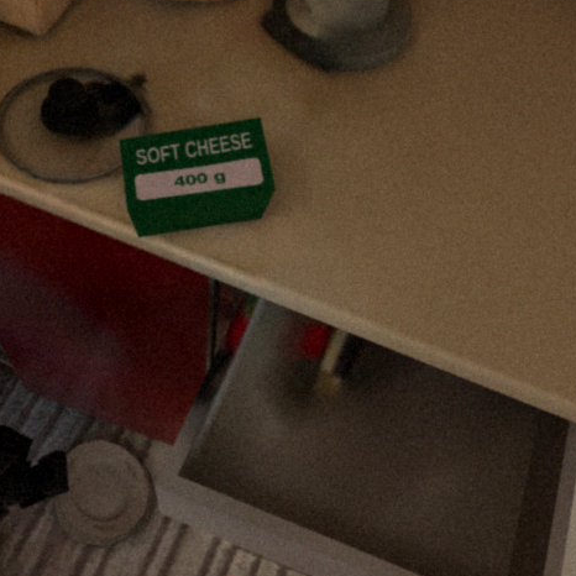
How big is the depth gap between point [214, 572] and the glass pot lid at pixel [33, 120]? (Unit: millimeters) Just the number.
571
Which is closer to where the photo was taken from, point [42, 114] or point [15, 511]?
point [42, 114]
Going by depth from the camera, is point [99, 72] the nearer one relative to the green container at pixel [229, 171]? Yes or no?
No.
I'd like to know the distance between the glass pot lid at pixel [33, 120] and the green container at pixel [229, 171]. (Unit: millimeters) Just the number.
228
Give me the range from the camera to point [89, 232]. (Unit: millimeters) Just the number.
790
I need to know if point [68, 533] is closer than 920 millimeters to the camera. Yes or no?
No.
